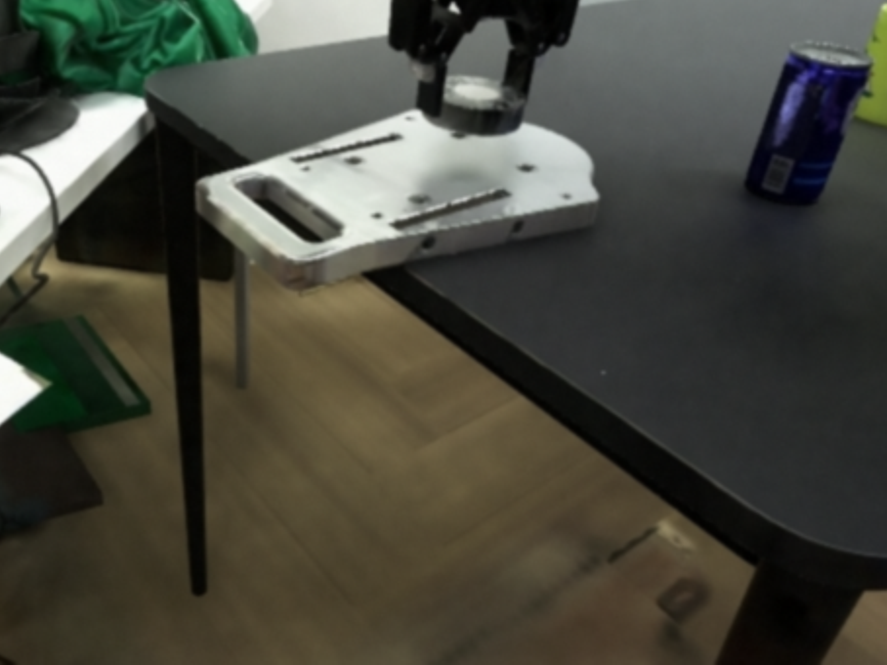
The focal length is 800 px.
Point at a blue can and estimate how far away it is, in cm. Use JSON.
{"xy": [813, 102], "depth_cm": 54.7}
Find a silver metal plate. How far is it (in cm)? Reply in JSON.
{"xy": [358, 194], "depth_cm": 51.9}
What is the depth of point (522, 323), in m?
0.438
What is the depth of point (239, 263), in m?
1.401
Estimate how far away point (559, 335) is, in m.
0.430
